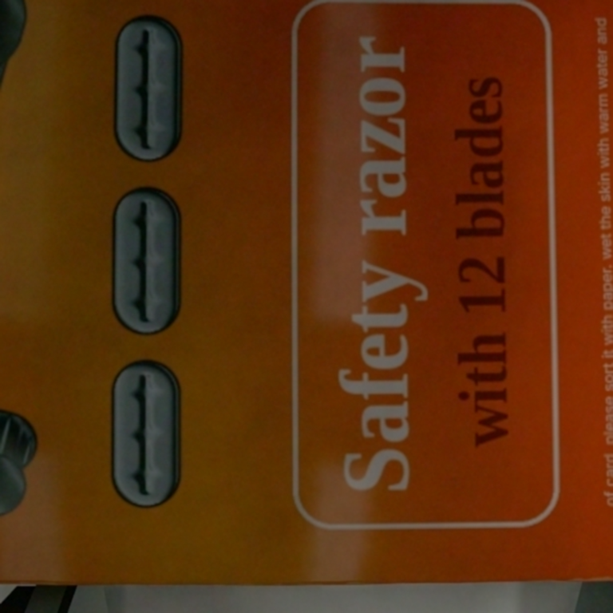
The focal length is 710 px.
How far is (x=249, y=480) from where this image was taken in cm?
10.9

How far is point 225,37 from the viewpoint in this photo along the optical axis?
111mm

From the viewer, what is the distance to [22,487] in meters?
0.108

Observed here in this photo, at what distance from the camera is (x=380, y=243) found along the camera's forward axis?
11.0cm

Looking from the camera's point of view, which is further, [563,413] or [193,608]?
[193,608]

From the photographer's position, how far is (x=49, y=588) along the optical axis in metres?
0.112

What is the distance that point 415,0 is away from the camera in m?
0.112

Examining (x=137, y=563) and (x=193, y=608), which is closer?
(x=137, y=563)

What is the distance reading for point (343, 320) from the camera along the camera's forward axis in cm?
11.0

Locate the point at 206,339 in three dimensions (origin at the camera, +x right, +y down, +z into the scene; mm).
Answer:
(-15, 5, 109)

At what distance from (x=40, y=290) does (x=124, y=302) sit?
0.013 meters

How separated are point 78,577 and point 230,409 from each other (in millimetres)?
34

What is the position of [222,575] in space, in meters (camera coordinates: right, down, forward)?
(-0.013, 0.041, 0.108)

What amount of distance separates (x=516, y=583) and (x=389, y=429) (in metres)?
0.070

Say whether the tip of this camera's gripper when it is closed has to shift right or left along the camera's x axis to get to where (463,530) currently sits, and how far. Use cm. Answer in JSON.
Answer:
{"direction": "right", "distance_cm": 1.8}

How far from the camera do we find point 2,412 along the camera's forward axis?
108 mm

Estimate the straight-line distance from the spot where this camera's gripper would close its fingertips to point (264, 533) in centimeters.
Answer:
2.9

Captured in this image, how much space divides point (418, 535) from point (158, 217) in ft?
0.207

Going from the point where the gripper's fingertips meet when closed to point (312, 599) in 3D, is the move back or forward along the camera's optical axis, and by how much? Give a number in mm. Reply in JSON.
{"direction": "forward", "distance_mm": 22}

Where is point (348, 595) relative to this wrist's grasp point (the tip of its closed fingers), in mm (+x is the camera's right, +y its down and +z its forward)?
(3, 16, 22)

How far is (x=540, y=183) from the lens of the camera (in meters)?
0.111

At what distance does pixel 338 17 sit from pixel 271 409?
62 millimetres

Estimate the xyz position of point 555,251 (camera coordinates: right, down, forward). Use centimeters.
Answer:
(3.9, -0.9, 11.0)
